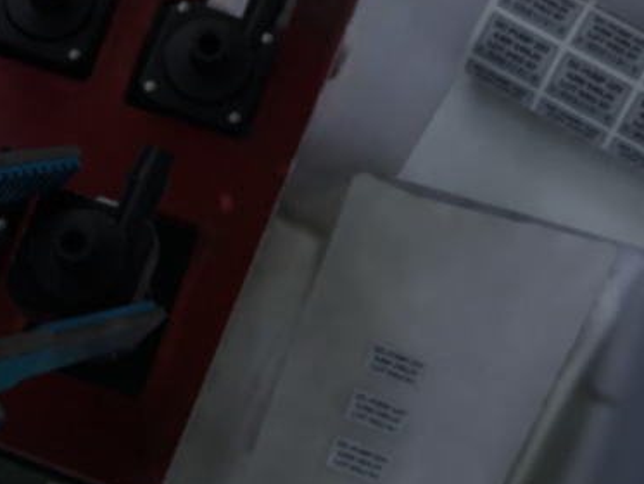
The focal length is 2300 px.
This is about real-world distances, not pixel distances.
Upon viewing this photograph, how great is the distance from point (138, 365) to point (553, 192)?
195mm

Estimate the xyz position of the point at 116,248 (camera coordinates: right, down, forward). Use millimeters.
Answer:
(-63, 2, 704)

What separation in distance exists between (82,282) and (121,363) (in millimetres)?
133

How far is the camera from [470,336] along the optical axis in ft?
2.948

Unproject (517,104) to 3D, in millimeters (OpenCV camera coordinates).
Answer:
(79, -56, 933)

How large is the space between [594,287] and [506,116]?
0.079 meters

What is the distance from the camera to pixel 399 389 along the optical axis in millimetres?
891

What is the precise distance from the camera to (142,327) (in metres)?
0.690

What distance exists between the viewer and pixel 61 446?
2.473 feet

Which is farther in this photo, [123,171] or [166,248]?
[166,248]

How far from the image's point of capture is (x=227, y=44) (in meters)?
0.775

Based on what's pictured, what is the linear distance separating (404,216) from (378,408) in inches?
3.11

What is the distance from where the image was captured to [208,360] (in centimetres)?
76.5

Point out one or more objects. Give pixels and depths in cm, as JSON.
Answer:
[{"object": "white label roll", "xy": [570, 121], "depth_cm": 90.3}, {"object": "printed label", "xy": [372, 408], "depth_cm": 88.7}, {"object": "black pump", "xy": [230, 73], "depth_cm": 78.5}, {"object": "backing paper", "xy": [396, 261], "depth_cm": 90.6}]

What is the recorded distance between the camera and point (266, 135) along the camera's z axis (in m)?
0.790

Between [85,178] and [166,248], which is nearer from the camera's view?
[85,178]

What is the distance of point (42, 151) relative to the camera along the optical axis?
69.9cm
